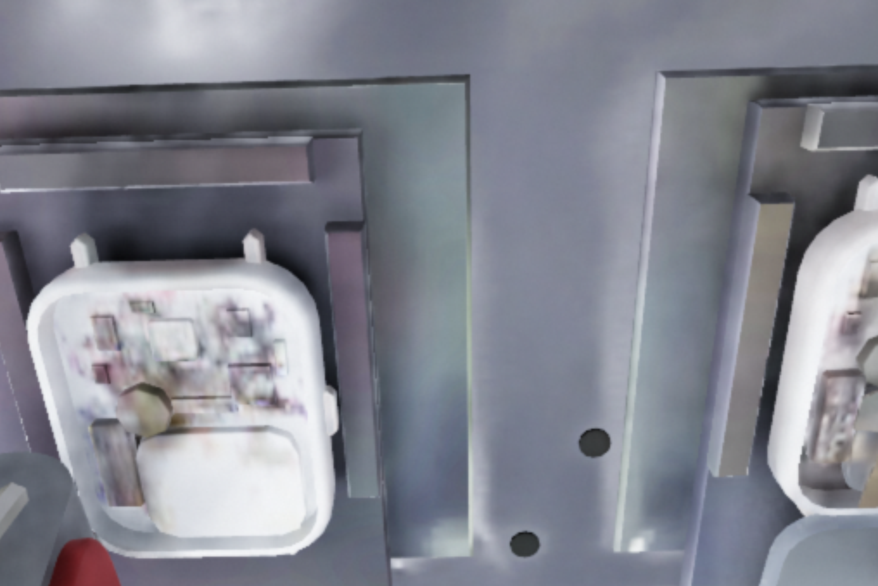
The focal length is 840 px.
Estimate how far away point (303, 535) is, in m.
0.124
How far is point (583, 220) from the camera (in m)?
0.118
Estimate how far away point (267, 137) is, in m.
0.106
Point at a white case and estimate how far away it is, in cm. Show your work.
Pixel: (232, 370)
Opposite edges: (43, 398), (335, 389)
Size in pixels = √((335 − 43)² + (398 − 389)²) = 292 px
Actual size ≈ 3.9 cm
Depth = focal length × actual size ÷ size in pixels = 840 × 3.9 ÷ 292 = 11.2 cm
